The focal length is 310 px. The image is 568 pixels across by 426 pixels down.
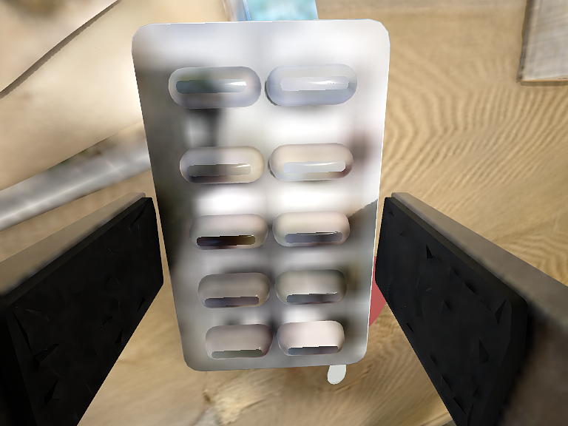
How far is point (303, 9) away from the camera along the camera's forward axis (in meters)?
0.16

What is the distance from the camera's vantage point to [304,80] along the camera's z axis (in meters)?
0.06

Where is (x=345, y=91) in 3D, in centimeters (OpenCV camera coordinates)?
(1.2, -2.5, 6.3)

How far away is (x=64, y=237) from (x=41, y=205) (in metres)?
0.16

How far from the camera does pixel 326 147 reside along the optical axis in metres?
0.07

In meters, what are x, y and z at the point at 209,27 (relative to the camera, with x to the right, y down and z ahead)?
(-0.015, -0.038, 0.064)

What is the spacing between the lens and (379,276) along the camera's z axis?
7.9 centimetres

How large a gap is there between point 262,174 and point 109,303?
0.04 meters

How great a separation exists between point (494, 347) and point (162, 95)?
7.3cm

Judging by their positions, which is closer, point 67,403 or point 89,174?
point 67,403

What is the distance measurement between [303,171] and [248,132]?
1.6 centimetres

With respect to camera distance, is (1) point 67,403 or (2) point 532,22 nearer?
(1) point 67,403

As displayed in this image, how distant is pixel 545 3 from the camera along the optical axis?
0.25 meters

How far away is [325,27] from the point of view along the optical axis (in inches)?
2.53

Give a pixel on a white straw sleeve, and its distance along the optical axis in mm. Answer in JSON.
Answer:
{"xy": [115, 151], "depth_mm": 182}

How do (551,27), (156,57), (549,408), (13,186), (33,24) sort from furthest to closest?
(551,27), (13,186), (33,24), (156,57), (549,408)

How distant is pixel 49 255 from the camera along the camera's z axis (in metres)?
0.04

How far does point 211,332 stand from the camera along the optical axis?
87 mm
